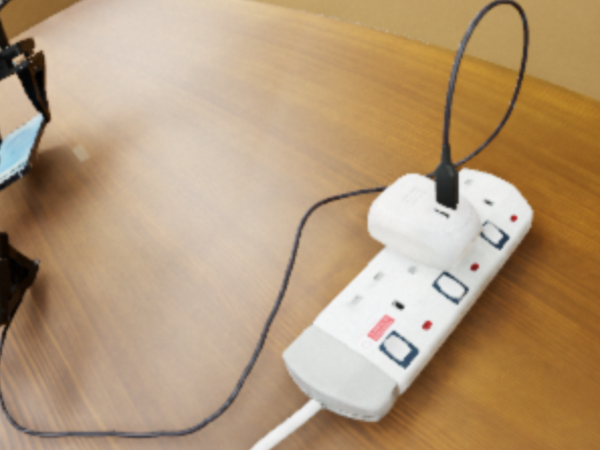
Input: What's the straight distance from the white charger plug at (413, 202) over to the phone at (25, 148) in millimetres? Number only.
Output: 431
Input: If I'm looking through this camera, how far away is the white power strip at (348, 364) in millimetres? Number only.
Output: 280
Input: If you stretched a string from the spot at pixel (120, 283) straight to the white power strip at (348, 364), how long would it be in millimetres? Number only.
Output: 215
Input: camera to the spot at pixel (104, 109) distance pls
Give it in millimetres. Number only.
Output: 634
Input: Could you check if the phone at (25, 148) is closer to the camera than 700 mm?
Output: yep
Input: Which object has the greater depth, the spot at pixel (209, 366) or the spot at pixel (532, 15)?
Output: spot at pixel (532, 15)
